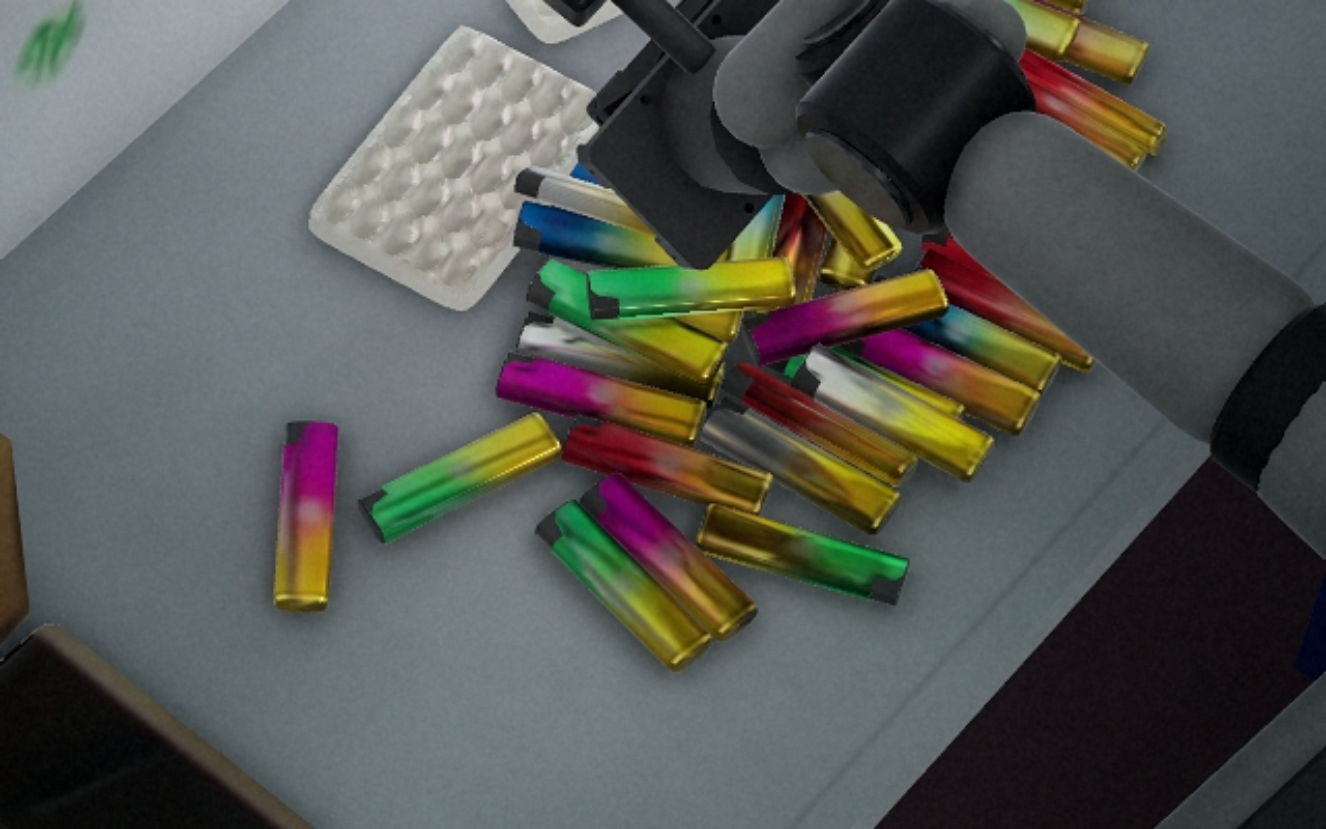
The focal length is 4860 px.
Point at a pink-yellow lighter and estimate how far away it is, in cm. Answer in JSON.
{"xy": [703, 599], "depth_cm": 183.9}
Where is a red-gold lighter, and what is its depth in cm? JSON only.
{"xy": [682, 477], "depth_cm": 186.9}
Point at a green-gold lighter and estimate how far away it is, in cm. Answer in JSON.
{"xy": [862, 566], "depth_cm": 185.1}
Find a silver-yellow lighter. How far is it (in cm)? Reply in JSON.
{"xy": [556, 342], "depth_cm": 190.0}
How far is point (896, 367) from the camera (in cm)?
190.3
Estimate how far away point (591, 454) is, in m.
1.873
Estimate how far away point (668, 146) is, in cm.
176.0
